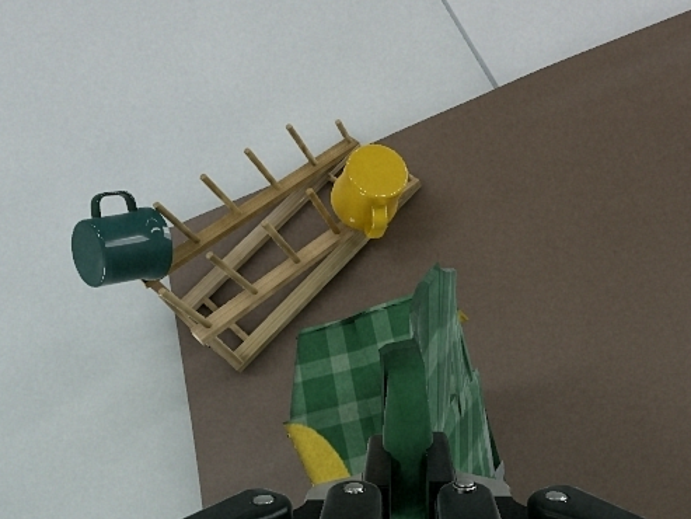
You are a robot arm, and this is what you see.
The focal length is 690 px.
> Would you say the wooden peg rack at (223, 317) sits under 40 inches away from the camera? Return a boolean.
true
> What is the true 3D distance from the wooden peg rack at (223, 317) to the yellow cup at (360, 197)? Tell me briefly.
Roughly 7.2 inches.
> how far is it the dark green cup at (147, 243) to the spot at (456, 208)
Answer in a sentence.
The distance is about 13.3 inches.
